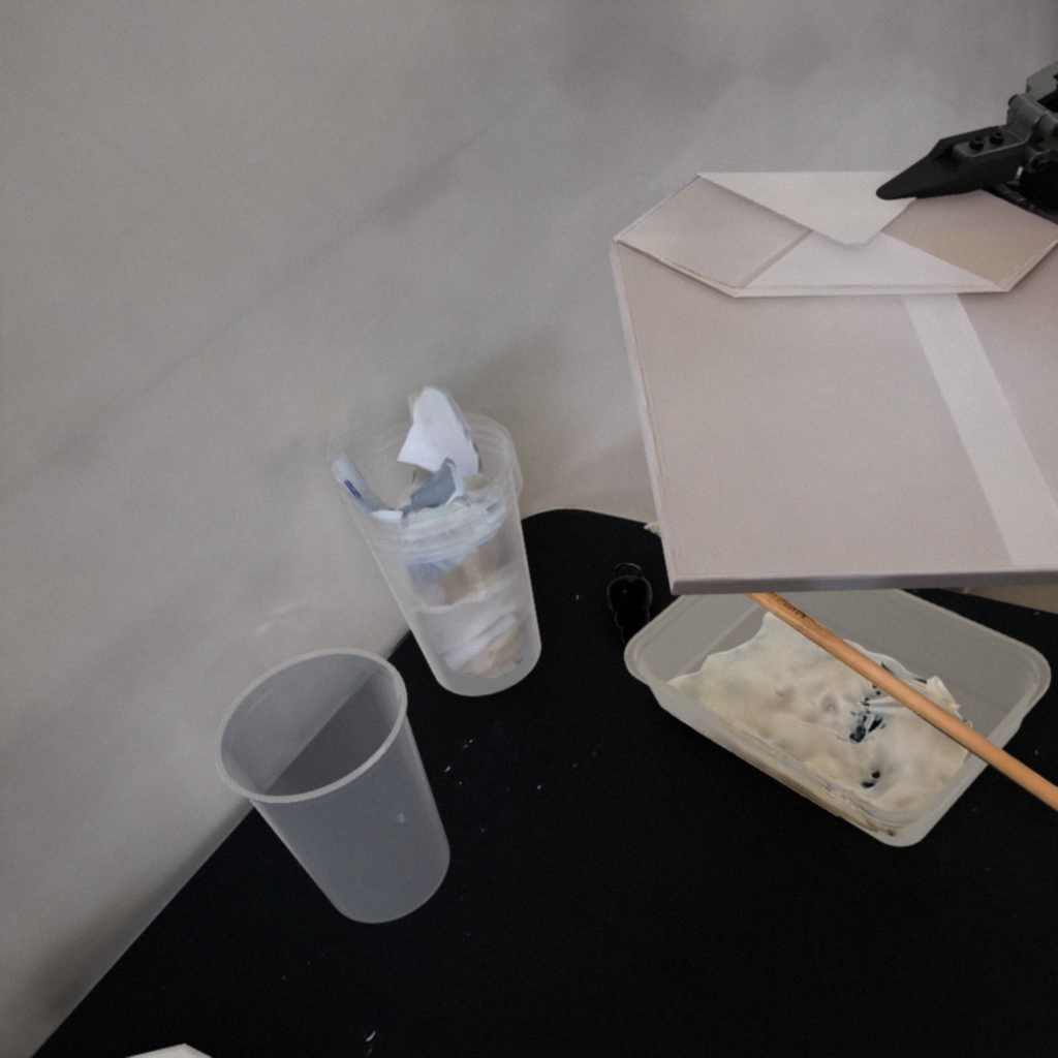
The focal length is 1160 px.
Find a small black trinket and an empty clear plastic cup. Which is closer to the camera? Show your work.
Small black trinket: at (634, 590), depth ≈ 64.4 cm
Empty clear plastic cup: at (325, 717), depth ≈ 53.7 cm
Compare the depths: 53.7 < 64.4
Closer to the camera: empty clear plastic cup
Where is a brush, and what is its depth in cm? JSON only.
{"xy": [813, 630], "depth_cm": 55.5}
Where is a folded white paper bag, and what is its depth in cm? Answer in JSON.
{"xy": [770, 301], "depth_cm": 40.7}
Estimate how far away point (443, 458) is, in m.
0.60
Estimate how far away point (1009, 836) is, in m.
0.50
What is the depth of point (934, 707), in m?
0.51
